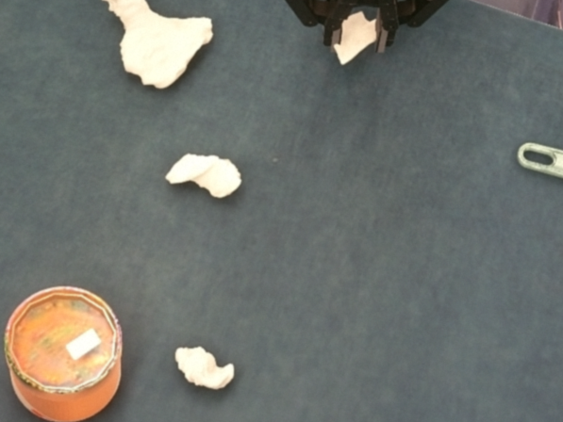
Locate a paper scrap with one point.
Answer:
(357, 29)

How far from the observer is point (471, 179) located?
1.87m

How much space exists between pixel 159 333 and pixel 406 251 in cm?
20.3

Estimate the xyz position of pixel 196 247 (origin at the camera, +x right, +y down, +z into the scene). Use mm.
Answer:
(-65, 28, 1829)

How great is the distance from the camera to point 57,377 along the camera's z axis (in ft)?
5.63

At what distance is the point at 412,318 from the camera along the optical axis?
181.2cm

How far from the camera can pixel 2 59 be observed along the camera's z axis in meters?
1.89

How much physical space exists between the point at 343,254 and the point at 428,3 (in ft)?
0.67

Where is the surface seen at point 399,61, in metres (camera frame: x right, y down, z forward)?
(0.095, -0.120, 1.910)

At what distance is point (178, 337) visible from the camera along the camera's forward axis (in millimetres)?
1796

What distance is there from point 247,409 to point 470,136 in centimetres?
29.3

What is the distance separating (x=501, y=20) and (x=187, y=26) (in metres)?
0.26

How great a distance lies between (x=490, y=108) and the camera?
189.5cm

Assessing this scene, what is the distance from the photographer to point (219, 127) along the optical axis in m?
1.88

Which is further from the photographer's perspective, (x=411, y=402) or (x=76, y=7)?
(x=76, y=7)

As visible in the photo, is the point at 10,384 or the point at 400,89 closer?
the point at 10,384

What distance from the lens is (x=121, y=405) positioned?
1.77 m
